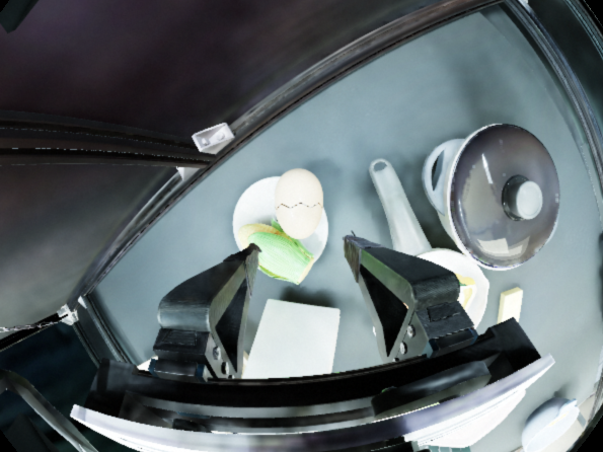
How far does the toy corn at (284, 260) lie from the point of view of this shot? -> 0.212 m
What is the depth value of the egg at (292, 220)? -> 0.197 m
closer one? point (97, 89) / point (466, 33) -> point (97, 89)
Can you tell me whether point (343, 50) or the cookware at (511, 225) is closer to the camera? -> the cookware at (511, 225)
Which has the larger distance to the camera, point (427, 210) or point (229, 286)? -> point (427, 210)
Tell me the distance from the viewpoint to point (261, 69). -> 0.175 m
